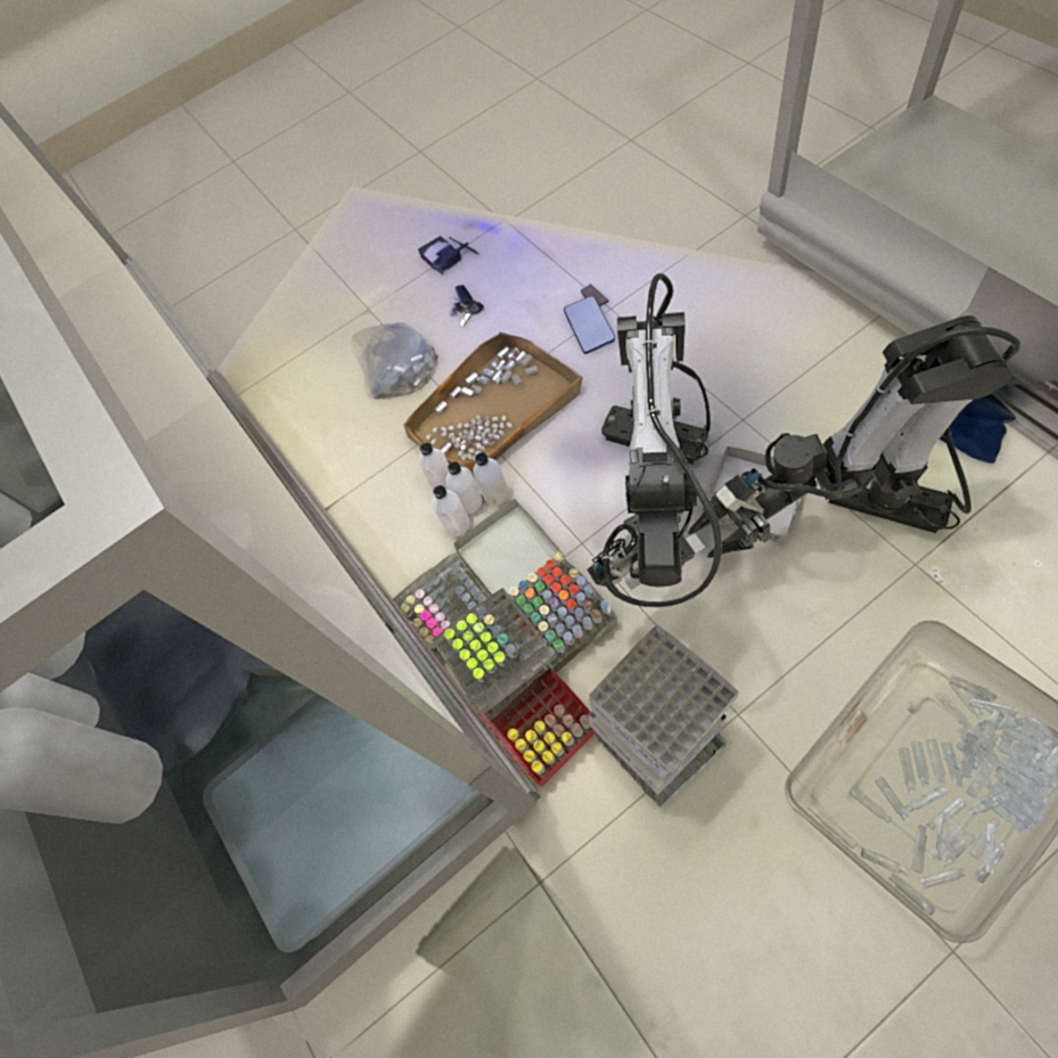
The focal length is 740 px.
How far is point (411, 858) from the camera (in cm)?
103.7
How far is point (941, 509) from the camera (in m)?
1.248
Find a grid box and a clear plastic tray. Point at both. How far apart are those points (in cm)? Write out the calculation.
Grid box: pixel (666, 711), depth: about 103.4 cm
Clear plastic tray: pixel (916, 713), depth: about 114.2 cm
Gap in the image plane: about 40.9 cm
Depth gap = 114.2 - 103.4 = 10.8 cm
Distance = sqrt(gap in the image plane^2 + depth gap^2) = sqrt(40.9^2 + 10.8^2) = 42.3 cm
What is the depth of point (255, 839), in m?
1.019
